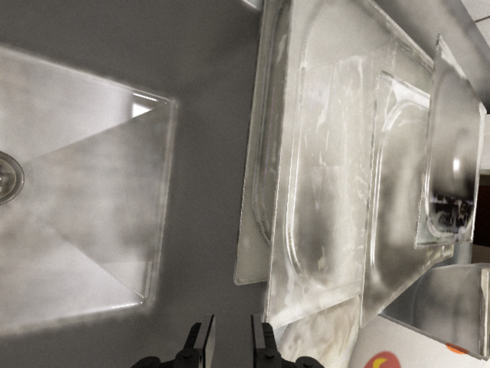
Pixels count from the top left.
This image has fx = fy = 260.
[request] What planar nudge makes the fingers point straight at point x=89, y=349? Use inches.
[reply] Left 7.5 inches, down 4.7 inches.
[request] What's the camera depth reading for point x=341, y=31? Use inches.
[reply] 9.6 inches.
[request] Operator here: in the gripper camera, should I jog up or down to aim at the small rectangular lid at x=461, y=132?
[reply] Up.
